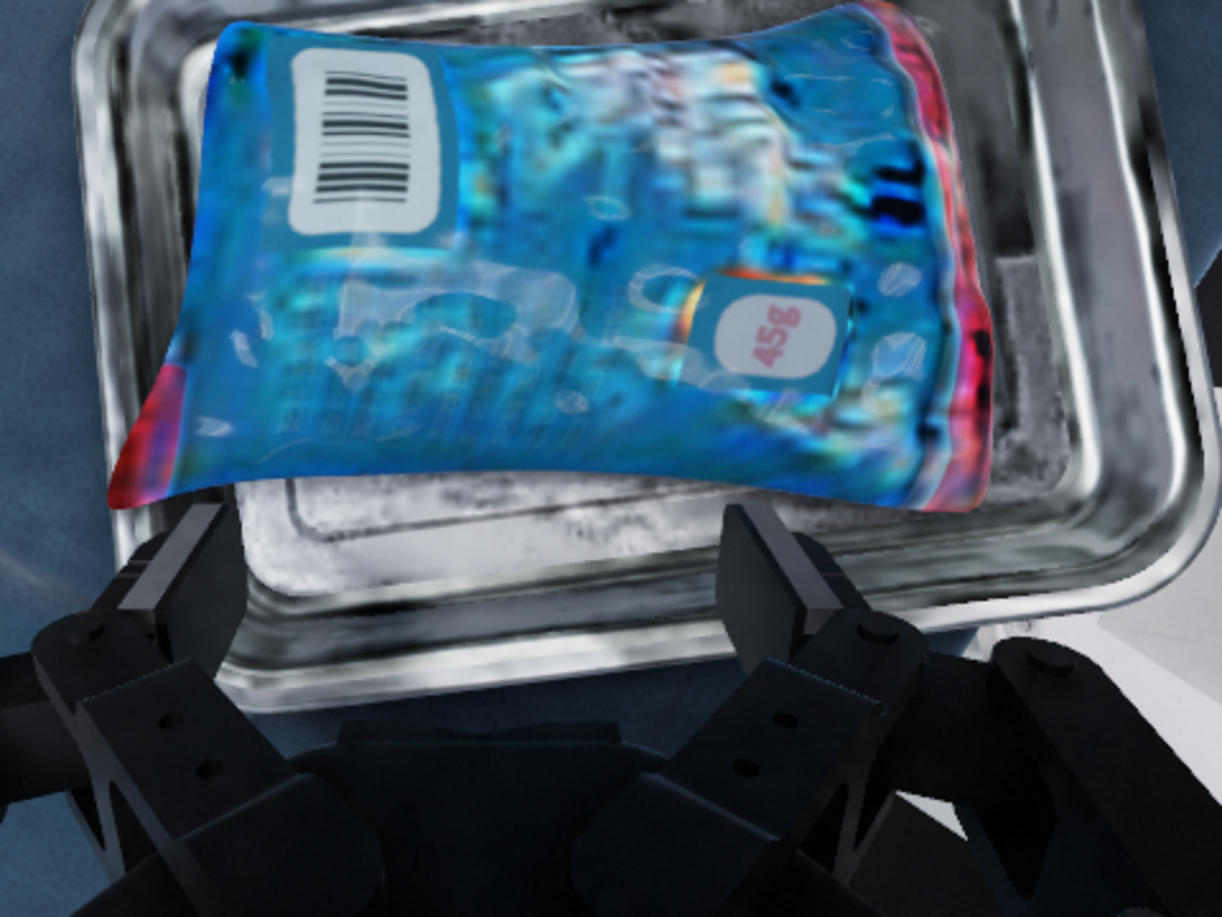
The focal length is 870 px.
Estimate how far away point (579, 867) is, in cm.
6.8
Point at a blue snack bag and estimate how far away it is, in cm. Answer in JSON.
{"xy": [632, 263], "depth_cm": 18.3}
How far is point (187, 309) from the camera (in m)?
0.196
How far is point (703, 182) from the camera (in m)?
0.184
